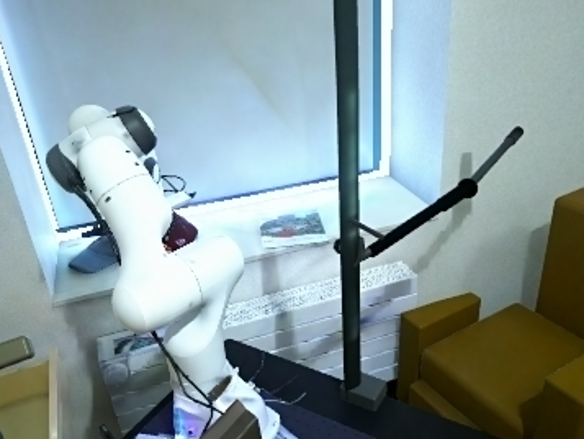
Give the depth of the blue-grey cap at pixel 102,254 relative to the camera. No need to be exact. -> 179 centimeters.
Estimate the distance from the camera to the printed magazine at pixel 305,223. No need to be exact. -> 194 centimeters.
Along the viewing direction, how far away is the spot at 535,20? No need to be exact. -> 175 centimeters.
What's the distance to the spot at 483,28 from the camera position? No need to be exact. -> 171 centimeters.
Can you measure the blue-grey cap at pixel 102,254 to the printed magazine at pixel 305,223? No need to be exact. -> 69 centimeters.
If I drew a straight line from the spot at 53,108 to the spot at 483,28, how long would it be? No need to be exact. -> 138 centimeters.
please estimate depth for the spot at 100,344
No need to be exact. -> 169 centimeters.
